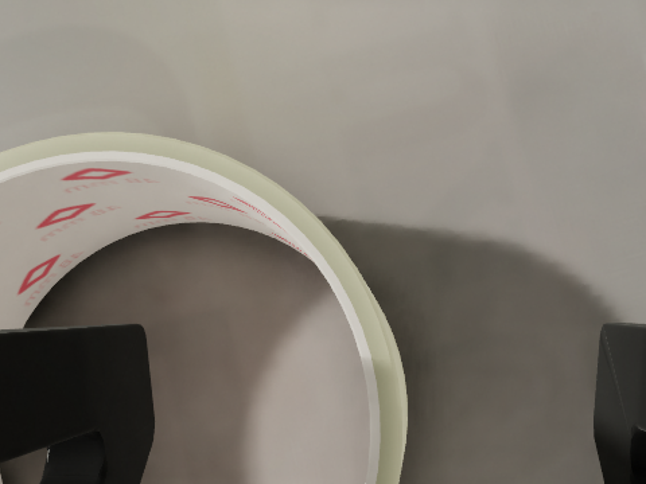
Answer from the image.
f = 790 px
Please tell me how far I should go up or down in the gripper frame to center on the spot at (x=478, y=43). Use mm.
up: 33
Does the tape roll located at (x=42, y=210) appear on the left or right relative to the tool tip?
left
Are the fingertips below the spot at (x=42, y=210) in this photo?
yes
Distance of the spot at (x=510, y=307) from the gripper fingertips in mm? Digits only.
71
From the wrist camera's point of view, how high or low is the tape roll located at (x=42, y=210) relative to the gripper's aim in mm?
up: 9
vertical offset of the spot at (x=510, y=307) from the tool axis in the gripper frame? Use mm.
down: 17
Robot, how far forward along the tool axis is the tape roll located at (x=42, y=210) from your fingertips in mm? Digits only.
42
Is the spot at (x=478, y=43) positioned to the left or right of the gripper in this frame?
right
